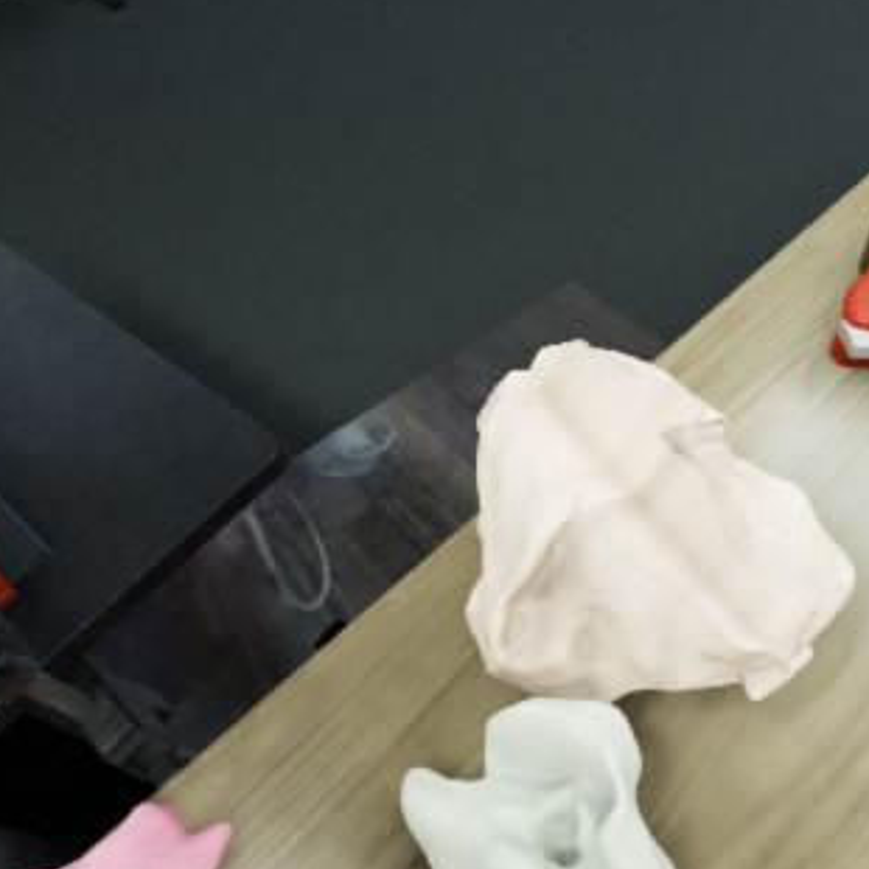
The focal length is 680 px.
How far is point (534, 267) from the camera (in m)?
1.686
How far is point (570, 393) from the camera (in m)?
0.382
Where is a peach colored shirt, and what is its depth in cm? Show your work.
Pixel: (724, 570)
Endpoints: (479, 514), (829, 535)
Apparent span = sqrt((829 - 479)^2 + (535 - 514)^2) = 351 px
Physical span: about 17.2 cm
Depth = focal length * physical span / apparent span = 680 * 17.2 / 351 = 33.3 cm
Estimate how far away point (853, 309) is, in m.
0.476
